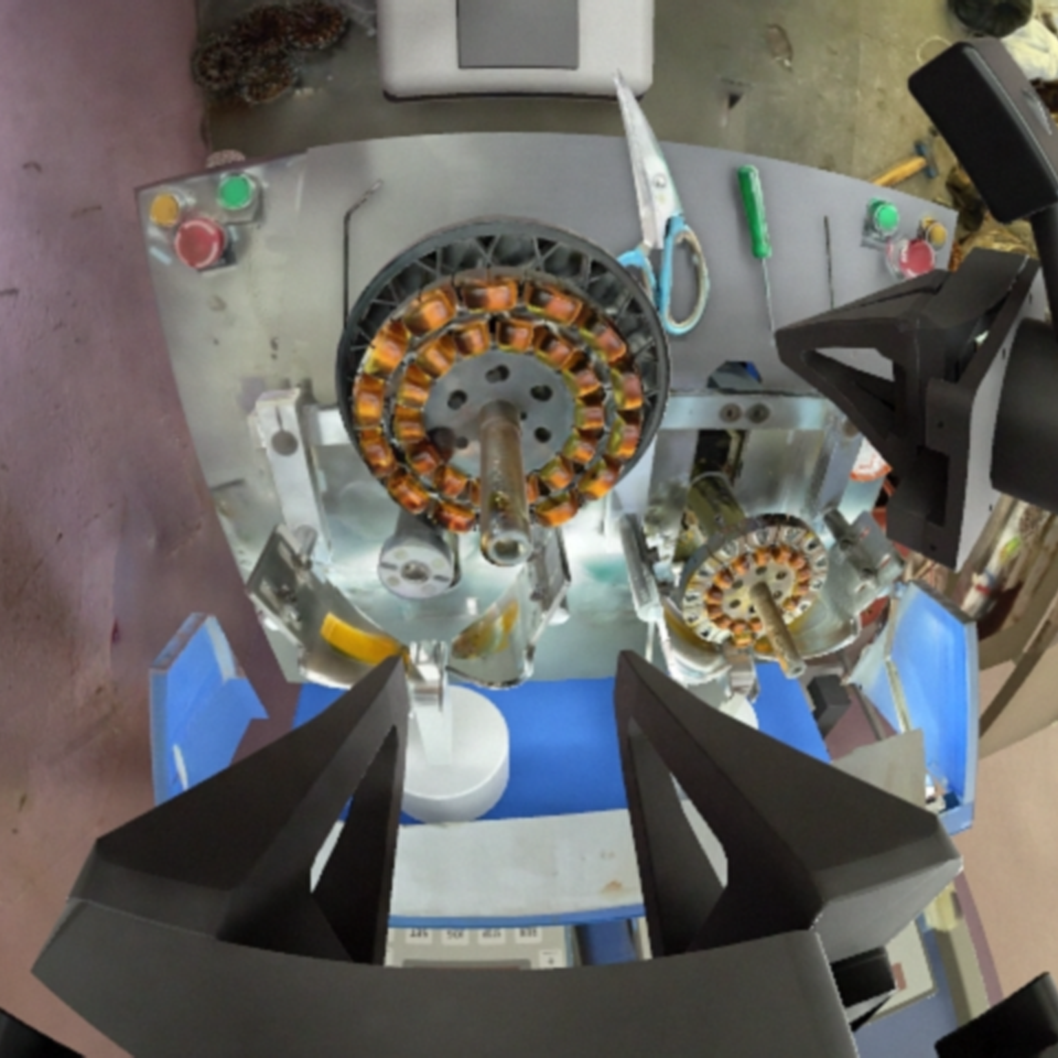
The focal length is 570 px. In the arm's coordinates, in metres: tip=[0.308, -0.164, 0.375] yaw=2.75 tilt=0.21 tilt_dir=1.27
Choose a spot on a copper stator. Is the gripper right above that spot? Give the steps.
Copper stator: pixel (468, 450)
Spot straight below the gripper: (490, 284)
Offset right in the picture ~ -0.013 m
Offset up in the picture ~ -0.036 m
Picture right, in the arm's axes = (cos(yaw), sin(yaw)) = (cos(2.75), sin(2.75)) = (-0.924, 0.382)
Picture up, in the arm's axes = (-sin(yaw), cos(yaw)) = (-0.382, -0.924)
Move = offset right * picture right + offset up * picture up = -0.013 * (-0.924, 0.382) + (-0.036) * (-0.382, -0.924) = (0.026, 0.028) m
Target = tip + move = (0.308, -0.164) + (0.026, 0.028) = (0.334, -0.136) m
Length of the move = sqrt(0.026**2 + 0.028**2) = 0.038 m
Lined up (within 0.02 m)? 0.038 >= 0.02, so no
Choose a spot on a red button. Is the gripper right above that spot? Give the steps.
Red button: pixel (199, 230)
Spot straight below the gripper: (490, 284)
Offset right in the picture ~ -0.207 m
Offset up in the picture ~ 0.064 m
Picture right, in the arm's axes = (cos(yaw), sin(yaw)) = (cos(2.75), sin(2.75)) = (-0.924, 0.382)
Picture up, in the arm's axes = (-sin(yaw), cos(yaw)) = (-0.382, -0.924)
Move = offset right * picture right + offset up * picture up = -0.207 * (-0.924, 0.382) + 0.064 * (-0.382, -0.924) = (0.167, -0.138) m
Target = tip + move = (0.308, -0.164) + (0.167, -0.138) = (0.475, -0.302) m
Length of the move = sqrt(0.167**2 + (-0.138)**2) = 0.217 m
Lined up (within 0.02 m)? 0.217 >= 0.02, so no
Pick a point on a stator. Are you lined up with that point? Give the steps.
Stator: pixel (739, 578)
Spot straight below the gripper: (490, 284)
Offset right in the picture ~ 0.187 m
Offset up in the picture ~ -0.192 m
Picture right, in the arm's axes = (cos(yaw), sin(yaw)) = (cos(2.75), sin(2.75)) = (-0.924, 0.382)
Picture up, in the arm's axes = (-sin(yaw), cos(yaw)) = (-0.382, -0.924)
Move = offset right * picture right + offset up * picture up = 0.187 * (-0.924, 0.382) + (-0.192) * (-0.382, -0.924) = (-0.099, 0.249) m
Target = tip + move = (0.308, -0.164) + (-0.099, 0.249) = (0.209, 0.085) m
Length of the move = sqrt((-0.099)**2 + 0.249**2) = 0.268 m
Lined up (within 0.02 m)? 0.268 >= 0.02, so no
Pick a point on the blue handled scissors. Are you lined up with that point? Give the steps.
Blue handled scissors: pixel (664, 203)
Spot straight below the gripper: (490, 284)
Offset right in the picture ~ 0.126 m
Offset up in the picture ~ 0.061 m
Picture right, in the arm's axes = (cos(yaw), sin(yaw)) = (cos(2.75), sin(2.75)) = (-0.924, 0.382)
Picture up, in the arm's axes = (-sin(yaw), cos(yaw)) = (-0.382, -0.924)
Move = offset right * picture right + offset up * picture up = 0.126 * (-0.924, 0.382) + 0.061 * (-0.382, -0.924) = (-0.140, -0.008) m
Target = tip + move = (0.308, -0.164) + (-0.140, -0.008) = (0.168, -0.172) m
Length of the move = sqrt((-0.140)**2 + (-0.008)**2) = 0.140 m
Lined up (within 0.02 m)? 0.140 >= 0.02, so no
